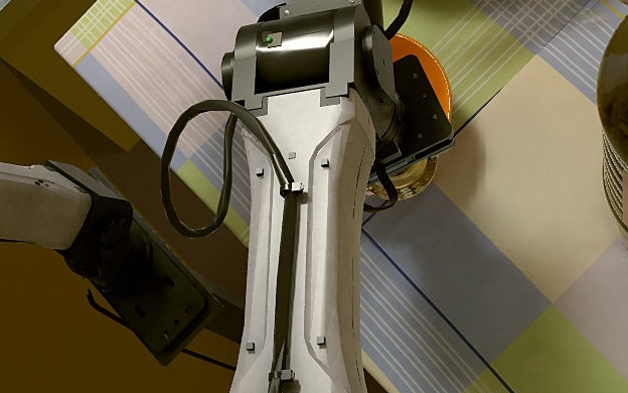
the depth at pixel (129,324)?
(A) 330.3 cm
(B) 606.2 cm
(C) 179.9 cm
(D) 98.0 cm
(D)
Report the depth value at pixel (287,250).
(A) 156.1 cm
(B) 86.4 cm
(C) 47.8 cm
(C)
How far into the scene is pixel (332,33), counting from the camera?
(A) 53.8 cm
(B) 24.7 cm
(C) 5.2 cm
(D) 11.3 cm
(A)
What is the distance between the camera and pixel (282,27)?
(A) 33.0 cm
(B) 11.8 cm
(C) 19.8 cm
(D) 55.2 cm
(D)
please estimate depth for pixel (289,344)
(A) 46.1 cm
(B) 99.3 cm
(A)
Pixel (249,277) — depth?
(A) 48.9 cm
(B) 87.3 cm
(A)
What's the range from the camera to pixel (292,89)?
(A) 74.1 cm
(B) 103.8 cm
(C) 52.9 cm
(C)
